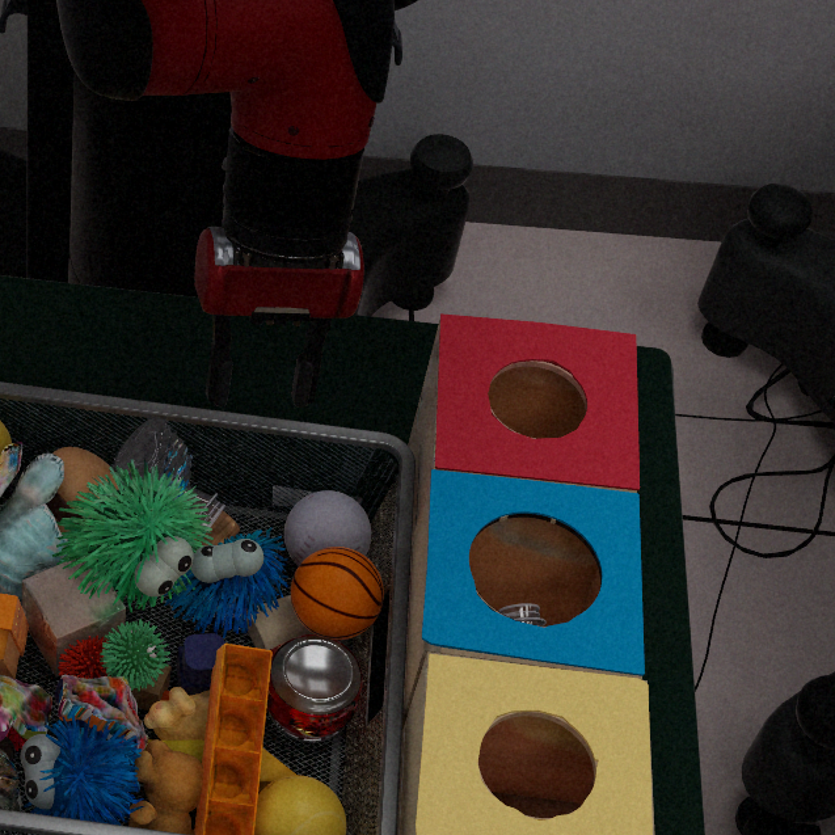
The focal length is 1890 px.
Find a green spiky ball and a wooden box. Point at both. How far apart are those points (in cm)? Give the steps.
Green spiky ball: at (118, 524), depth ≈ 120.1 cm
Wooden box: at (532, 392), depth ≈ 129.3 cm
Gap across the image ≈ 29.2 cm
Depth gap = 129.3 - 120.1 = 9.2 cm
Total distance = √(gap across the image² + depth gap²) = √(29.2² + 9.2²) = 30.6 cm
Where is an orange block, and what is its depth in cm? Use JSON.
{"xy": [222, 784], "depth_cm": 115.6}
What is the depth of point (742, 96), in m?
2.381
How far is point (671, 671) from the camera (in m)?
1.267
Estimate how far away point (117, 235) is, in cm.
162.8
